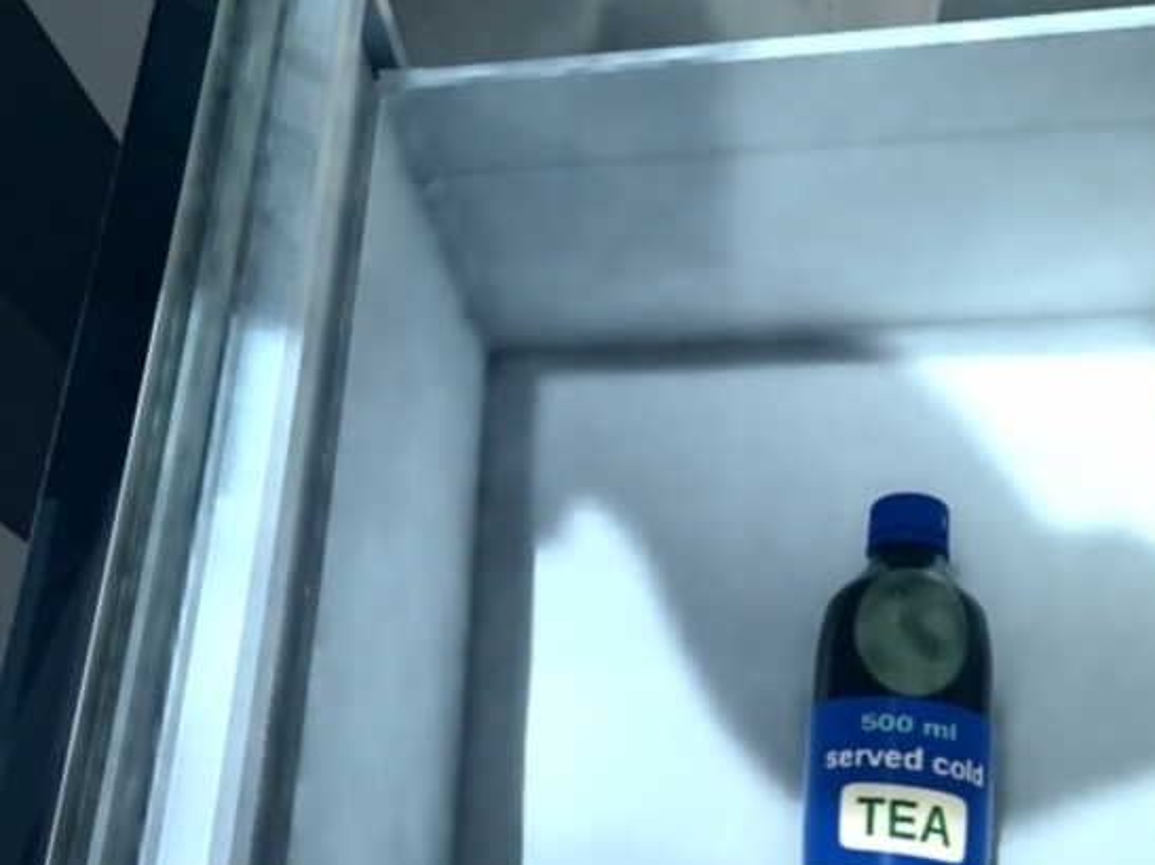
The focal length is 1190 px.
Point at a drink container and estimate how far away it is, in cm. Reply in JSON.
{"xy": [921, 838], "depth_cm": 38.6}
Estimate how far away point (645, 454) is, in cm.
52.8
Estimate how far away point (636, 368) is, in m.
0.546
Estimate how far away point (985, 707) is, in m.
0.412
